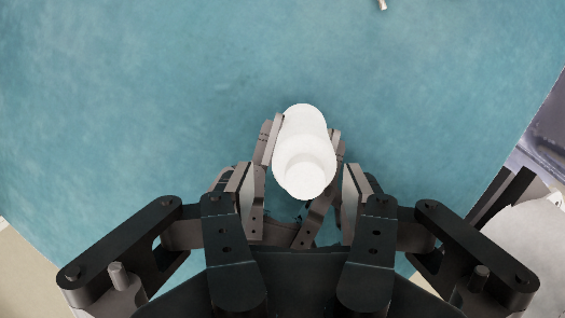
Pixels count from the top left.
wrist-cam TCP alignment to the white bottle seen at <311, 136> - 1 centimetre right, 2 centimetres up
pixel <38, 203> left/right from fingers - 36 centimetres left
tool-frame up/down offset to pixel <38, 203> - 11 centimetres down
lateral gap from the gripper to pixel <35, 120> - 32 centimetres left
